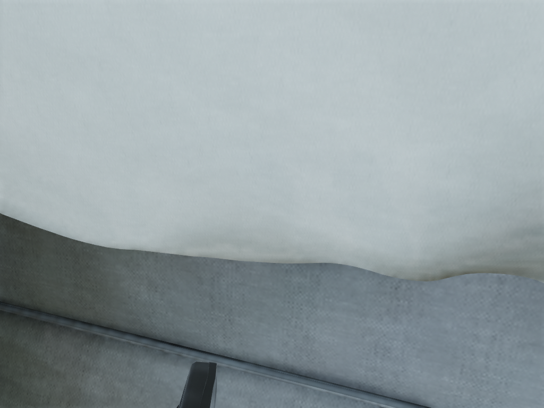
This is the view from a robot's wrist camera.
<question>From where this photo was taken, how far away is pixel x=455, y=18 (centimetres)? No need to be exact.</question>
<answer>Roughly 12cm.</answer>
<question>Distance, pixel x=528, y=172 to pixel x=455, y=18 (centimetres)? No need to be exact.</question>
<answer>Roughly 4cm.</answer>
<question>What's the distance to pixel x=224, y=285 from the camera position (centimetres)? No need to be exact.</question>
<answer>Roughly 29cm.</answer>
